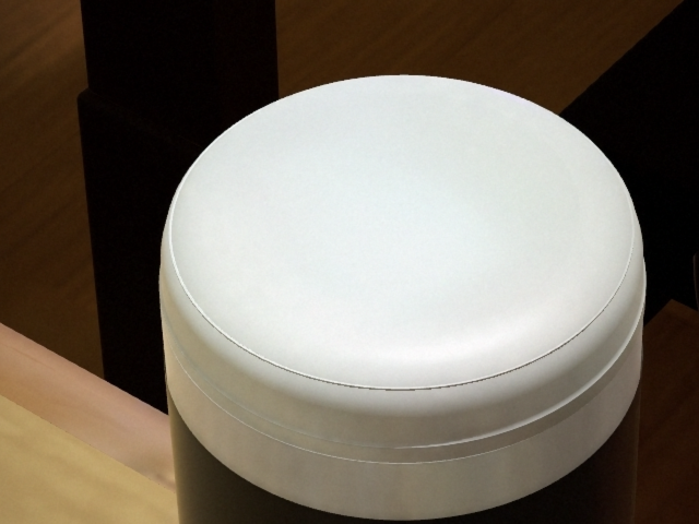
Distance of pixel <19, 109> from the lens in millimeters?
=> roughly 2070 millimeters
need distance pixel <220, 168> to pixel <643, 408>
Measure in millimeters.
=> roughly 1342 millimeters
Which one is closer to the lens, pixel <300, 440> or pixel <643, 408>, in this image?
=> pixel <300, 440>
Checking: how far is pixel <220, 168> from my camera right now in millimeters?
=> roughly 536 millimeters
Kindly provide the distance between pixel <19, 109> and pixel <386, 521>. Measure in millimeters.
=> roughly 1575 millimeters
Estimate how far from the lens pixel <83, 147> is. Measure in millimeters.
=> roughly 1379 millimeters
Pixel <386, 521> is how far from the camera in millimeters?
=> roughly 518 millimeters
